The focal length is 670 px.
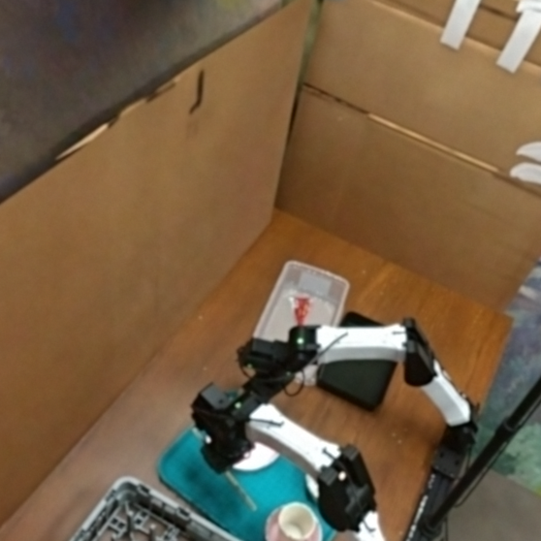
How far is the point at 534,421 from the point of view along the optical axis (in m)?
2.236

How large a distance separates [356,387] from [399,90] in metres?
0.782

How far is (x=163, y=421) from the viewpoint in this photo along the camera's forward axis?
5.226 ft

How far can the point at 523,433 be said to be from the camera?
90.53 inches

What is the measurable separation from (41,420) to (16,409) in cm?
11.1

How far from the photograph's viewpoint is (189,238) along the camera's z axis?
1.575 m

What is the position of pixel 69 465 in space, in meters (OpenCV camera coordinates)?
(-0.442, 0.433, 1.483)

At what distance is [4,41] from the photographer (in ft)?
2.928

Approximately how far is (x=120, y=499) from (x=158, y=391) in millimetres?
313

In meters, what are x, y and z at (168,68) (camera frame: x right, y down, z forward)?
(-0.193, -0.385, 1.303)

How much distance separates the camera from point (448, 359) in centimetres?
186.1

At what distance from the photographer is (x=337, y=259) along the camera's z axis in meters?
2.071

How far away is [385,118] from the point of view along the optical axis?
1806 mm

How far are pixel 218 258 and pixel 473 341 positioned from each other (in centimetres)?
77.9

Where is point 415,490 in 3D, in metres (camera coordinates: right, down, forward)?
(0.348, 0.526, 1.564)

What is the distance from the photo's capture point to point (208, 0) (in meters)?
1.329

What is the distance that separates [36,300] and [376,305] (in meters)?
1.103
